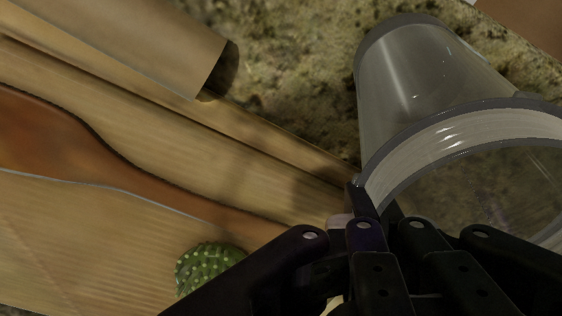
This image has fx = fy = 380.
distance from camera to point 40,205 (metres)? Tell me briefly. About 0.322 m from the camera.
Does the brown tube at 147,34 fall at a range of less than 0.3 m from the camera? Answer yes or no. yes
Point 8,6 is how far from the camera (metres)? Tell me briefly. About 0.244 m.
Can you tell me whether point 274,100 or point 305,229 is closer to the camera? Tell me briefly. I'd say point 305,229.
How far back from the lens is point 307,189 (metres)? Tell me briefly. It's about 0.305 m away.
